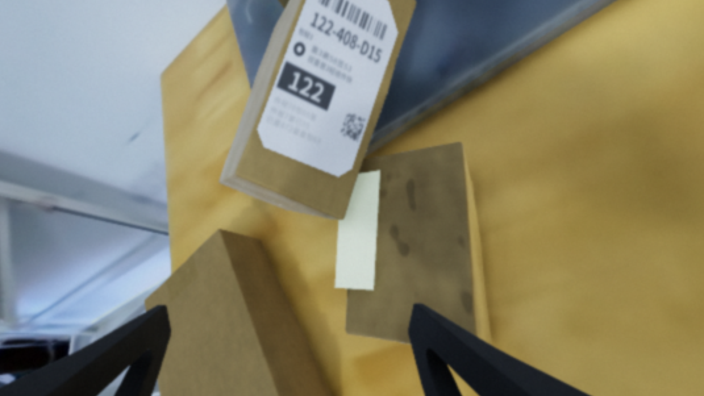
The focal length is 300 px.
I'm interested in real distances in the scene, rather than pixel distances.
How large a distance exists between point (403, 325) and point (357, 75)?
0.512 ft

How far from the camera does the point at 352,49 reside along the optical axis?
20.0 centimetres

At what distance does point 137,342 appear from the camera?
0.076 meters

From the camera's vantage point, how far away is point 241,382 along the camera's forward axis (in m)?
0.213

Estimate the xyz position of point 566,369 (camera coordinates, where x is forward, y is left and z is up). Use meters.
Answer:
(0.206, -0.120, -0.101)

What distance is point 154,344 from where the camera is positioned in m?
0.087

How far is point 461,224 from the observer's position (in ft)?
0.589

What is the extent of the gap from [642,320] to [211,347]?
0.286 m

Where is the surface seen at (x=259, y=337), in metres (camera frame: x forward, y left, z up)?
(0.222, 0.076, -0.109)

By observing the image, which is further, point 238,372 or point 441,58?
point 441,58

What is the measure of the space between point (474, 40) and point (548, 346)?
9.18 inches

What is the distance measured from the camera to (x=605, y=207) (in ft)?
0.739

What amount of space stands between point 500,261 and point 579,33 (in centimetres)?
18.1

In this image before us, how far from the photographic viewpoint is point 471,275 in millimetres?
171

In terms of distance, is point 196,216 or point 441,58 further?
point 196,216

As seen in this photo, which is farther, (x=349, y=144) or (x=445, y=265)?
(x=349, y=144)

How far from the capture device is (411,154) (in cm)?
20.5
